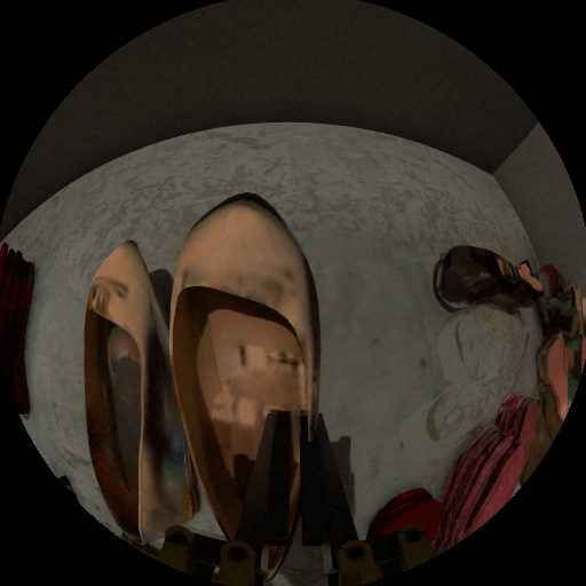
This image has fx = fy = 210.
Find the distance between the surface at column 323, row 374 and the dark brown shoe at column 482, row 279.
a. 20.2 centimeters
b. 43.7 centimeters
a.
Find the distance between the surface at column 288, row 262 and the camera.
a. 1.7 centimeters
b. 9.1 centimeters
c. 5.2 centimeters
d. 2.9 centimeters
b.
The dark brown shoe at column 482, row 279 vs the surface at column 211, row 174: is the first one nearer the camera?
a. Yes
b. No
a.
